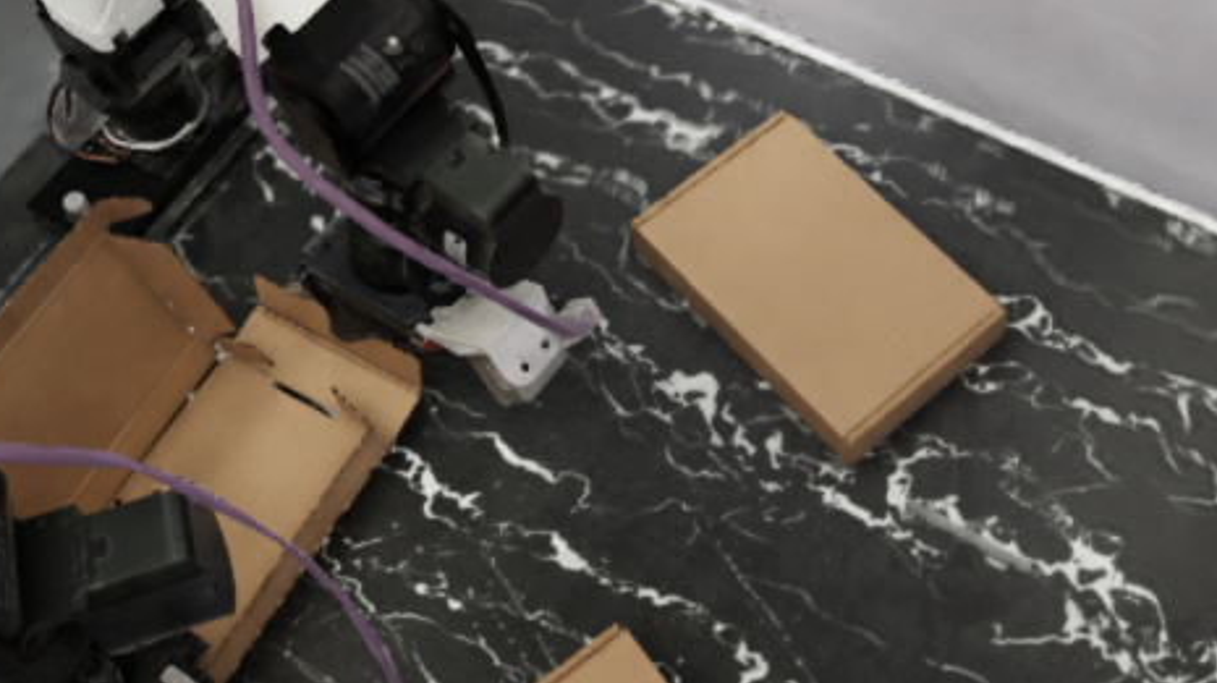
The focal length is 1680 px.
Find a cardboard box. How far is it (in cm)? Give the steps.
Position in the image: (872, 344)
Edges: (707, 164), (932, 394)
Size in the image = sqrt((932 - 707)^2 + (394 - 164)^2) = 322 px
Physical size ≈ 21.1 cm
Distance from the camera = focal length * physical size / size in the image = 1680 * 21.1 / 322 = 110.1 cm
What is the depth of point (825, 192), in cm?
107.8
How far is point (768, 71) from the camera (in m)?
1.175
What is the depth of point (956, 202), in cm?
111.0
